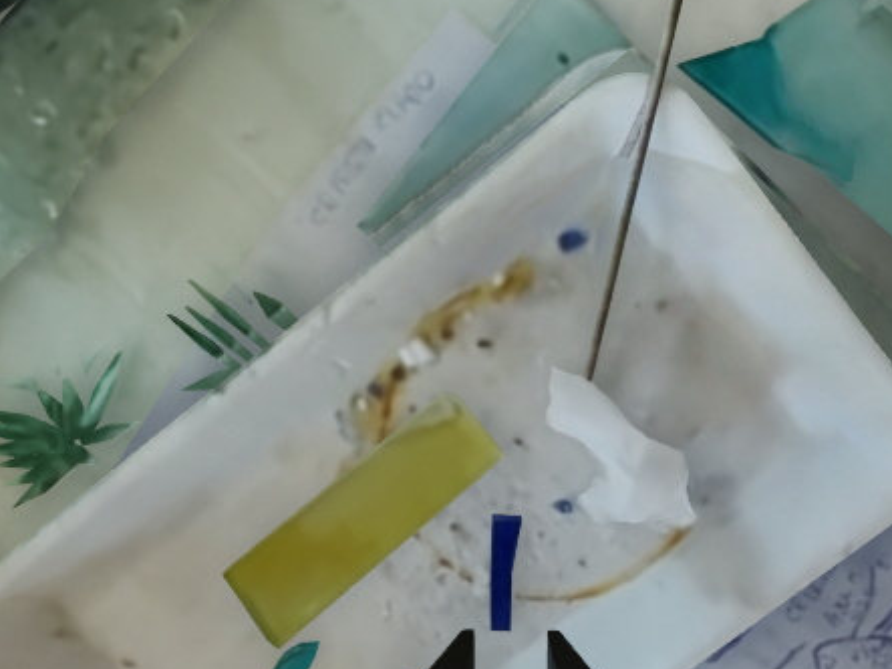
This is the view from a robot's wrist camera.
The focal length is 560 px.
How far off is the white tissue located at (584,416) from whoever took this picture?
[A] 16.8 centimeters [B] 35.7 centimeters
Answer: A
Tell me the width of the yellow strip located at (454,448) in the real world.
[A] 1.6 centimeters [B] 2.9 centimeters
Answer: B
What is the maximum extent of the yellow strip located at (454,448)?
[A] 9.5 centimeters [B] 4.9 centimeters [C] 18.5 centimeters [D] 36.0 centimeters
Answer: A
